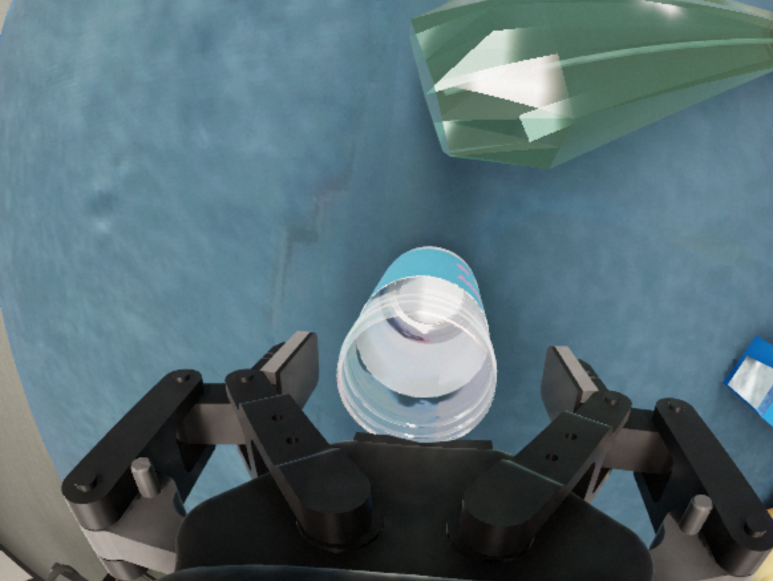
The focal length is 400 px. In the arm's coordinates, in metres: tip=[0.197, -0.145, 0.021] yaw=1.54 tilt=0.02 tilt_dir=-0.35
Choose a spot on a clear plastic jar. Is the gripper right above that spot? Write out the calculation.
Clear plastic jar: pixel (420, 366)
Going straight down, the gripper lands at: (437, 295)
Offset right in the picture ≈ -0.006 m
Offset up in the picture ≈ -0.025 m
Picture right, in the arm's axes = (cos(yaw), sin(yaw)) = (cos(1.54), sin(1.54)) = (0.031, 1.000)
Picture up, in the arm's axes = (-sin(yaw), cos(yaw)) = (-1.000, 0.031)
Move = offset right · picture right + offset up · picture up = -0.006 · (0.031, 1.000) + (-0.025) · (-1.000, 0.031) = (0.025, -0.007) m
Target = tip + move = (0.197, -0.145) + (0.025, -0.007) = (0.222, -0.152) m
Distance to move = √(0.025² + (-0.007)²) = 0.026 m
Lined up (within 0.02 m)? 0.026 ≥ 0.02, so no
